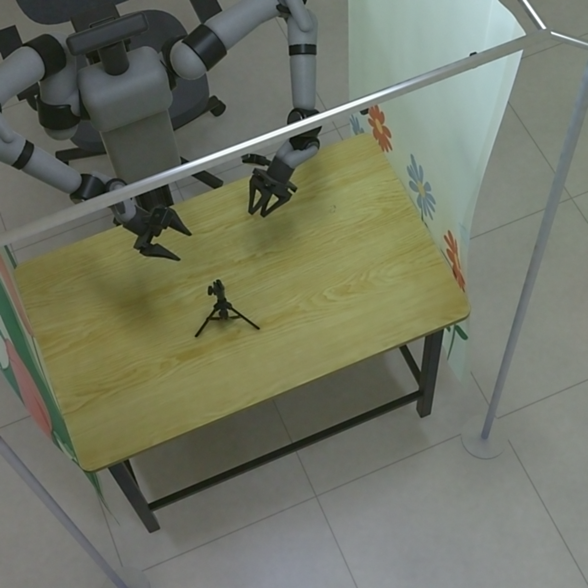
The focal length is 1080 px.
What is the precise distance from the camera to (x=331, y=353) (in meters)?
2.617

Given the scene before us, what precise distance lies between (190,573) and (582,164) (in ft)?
6.190

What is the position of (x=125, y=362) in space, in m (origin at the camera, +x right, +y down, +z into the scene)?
(-0.410, 0.167, 2.635)

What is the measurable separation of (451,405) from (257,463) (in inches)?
25.50

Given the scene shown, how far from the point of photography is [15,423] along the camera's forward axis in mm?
3376

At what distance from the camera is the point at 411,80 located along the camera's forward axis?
1686 millimetres

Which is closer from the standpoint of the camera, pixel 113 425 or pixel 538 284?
pixel 113 425

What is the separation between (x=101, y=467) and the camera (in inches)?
99.03

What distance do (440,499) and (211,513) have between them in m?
0.678

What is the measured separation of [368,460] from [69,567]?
36.70 inches

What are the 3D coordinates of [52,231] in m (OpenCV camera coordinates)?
(-0.827, -0.214, 3.699)

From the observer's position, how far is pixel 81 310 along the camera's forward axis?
2.709 metres

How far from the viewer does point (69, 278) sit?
108.44 inches

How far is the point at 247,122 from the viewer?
3.868m

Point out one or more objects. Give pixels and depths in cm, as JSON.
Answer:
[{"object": "black tabletop tripod", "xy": [217, 291], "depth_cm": 252.2}]

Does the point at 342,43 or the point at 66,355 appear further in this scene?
the point at 342,43

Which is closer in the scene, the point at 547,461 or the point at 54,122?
the point at 54,122

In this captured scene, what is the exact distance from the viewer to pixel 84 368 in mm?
2634
